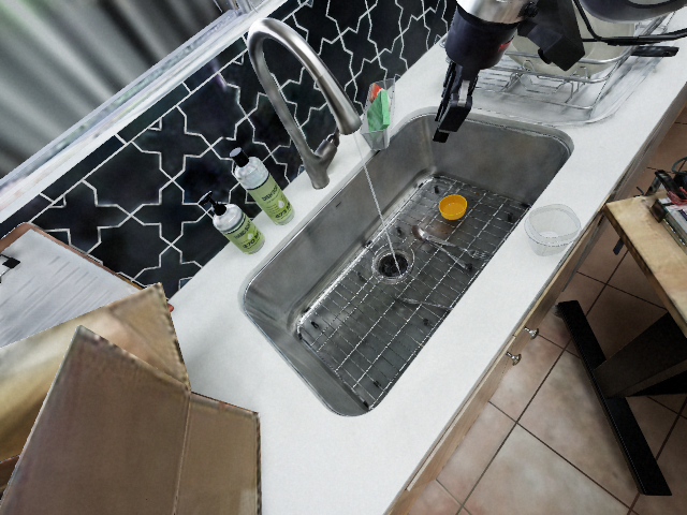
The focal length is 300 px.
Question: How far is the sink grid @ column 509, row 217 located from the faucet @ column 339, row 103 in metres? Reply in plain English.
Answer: They're about 0.593 m apart.

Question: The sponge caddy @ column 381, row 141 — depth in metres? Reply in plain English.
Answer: About 0.768 m.

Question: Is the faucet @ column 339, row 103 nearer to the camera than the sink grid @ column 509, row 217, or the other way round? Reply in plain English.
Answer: I'd say the faucet.

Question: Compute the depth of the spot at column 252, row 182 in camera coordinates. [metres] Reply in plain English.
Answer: I'd say 0.647 m.

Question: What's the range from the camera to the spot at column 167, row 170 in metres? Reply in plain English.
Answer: It's 0.624 m away.

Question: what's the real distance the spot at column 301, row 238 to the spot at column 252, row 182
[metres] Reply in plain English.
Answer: Close to 0.191 m.

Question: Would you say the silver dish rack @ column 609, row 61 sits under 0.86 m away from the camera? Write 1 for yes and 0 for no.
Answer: 1

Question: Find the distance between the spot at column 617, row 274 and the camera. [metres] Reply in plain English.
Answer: Somewhere near 1.278 m.

